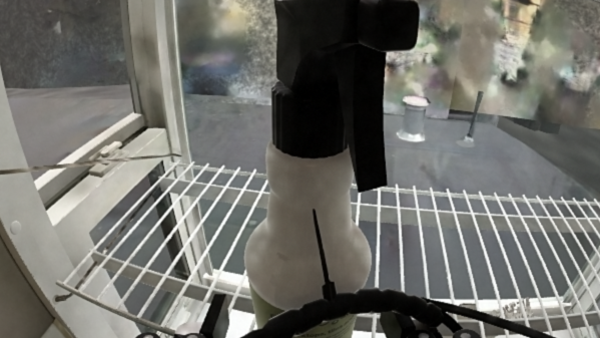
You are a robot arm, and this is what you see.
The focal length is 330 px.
Compared with the jaws, the point at (117, 193) is off to the left.
The point at (58, 335) has a depth from the camera of 27 centimeters.
The planar move that aligns the end effector with the point at (58, 335) is 28 centimeters left and 14 centimeters down.
